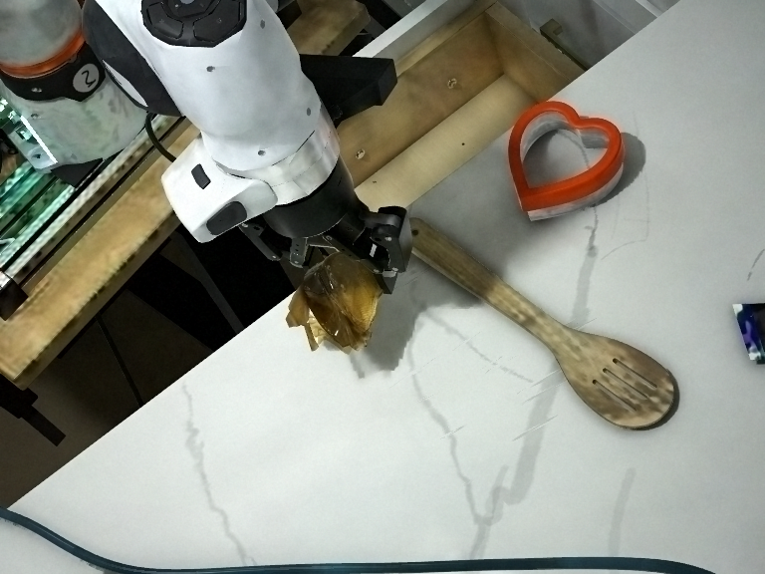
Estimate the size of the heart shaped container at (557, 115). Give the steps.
Real size ≈ 9.8 cm
Edges: (510, 169), (622, 141)
Size in the image = √((622 − 510)² + (169 − 141)²) = 115 px
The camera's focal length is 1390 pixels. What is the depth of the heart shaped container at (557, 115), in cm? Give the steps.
Distance = focal length × real size / size in the image = 1390 × 9.8 / 115 = 118.5 cm
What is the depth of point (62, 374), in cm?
240.7
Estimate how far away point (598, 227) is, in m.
1.186
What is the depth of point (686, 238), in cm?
115.8
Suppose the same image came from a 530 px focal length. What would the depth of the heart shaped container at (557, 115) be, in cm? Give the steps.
Distance = focal length × real size / size in the image = 530 × 9.8 / 115 = 45.2 cm
